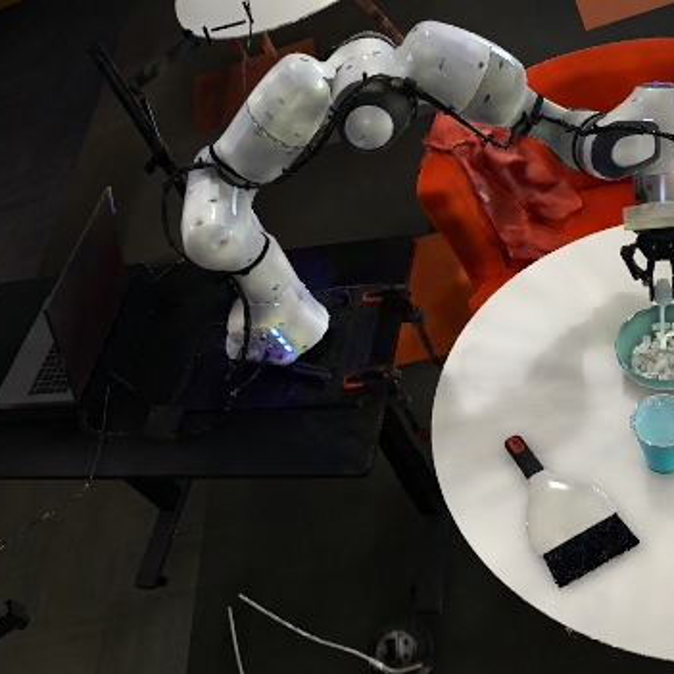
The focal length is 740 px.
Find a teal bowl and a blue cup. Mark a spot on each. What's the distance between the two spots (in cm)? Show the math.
Teal bowl: pixel (636, 329), depth ≈ 136.6 cm
Blue cup: pixel (655, 423), depth ≈ 122.2 cm
Difference in the image plane ≈ 16.6 cm
Depth difference = 136.6 − 122.2 = 14.4 cm
Total distance = √(difference in the image plane² + depth difference²) = √(16.6² + 14.4²) = 22.0 cm
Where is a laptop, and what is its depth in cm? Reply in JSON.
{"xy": [100, 290], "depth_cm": 152.2}
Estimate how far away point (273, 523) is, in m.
2.326
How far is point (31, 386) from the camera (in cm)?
160.1
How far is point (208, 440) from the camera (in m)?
1.489
